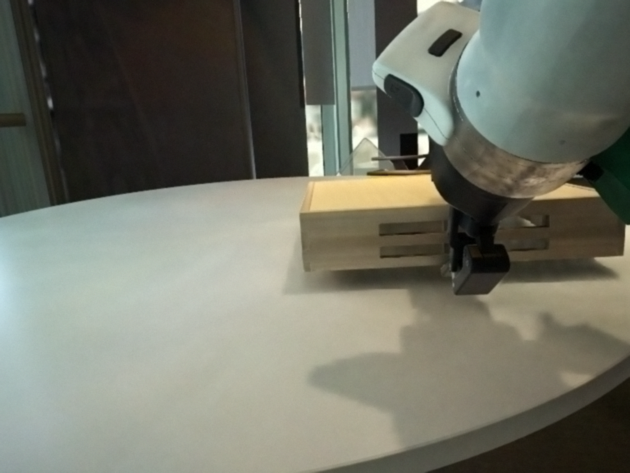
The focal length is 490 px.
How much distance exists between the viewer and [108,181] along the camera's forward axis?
143.1 centimetres

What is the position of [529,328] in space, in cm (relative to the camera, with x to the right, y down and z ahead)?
(15.0, 6.4, 34.0)

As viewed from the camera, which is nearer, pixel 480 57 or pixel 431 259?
pixel 480 57

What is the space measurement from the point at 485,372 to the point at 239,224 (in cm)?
48.3

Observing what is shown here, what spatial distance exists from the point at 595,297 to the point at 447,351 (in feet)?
0.503

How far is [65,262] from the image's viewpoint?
573 mm

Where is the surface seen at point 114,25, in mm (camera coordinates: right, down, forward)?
(-601, -633, 1460)

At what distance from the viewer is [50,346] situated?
35.8cm

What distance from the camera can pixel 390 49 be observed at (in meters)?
0.285

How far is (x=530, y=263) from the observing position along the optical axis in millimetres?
473

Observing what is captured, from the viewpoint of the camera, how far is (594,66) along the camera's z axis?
0.556ft

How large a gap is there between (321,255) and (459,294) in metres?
0.122

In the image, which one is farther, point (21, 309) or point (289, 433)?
point (21, 309)

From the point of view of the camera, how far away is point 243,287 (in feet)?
1.495

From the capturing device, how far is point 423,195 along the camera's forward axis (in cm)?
49.6

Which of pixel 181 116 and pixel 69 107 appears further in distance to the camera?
pixel 181 116

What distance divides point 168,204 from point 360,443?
76.0 cm
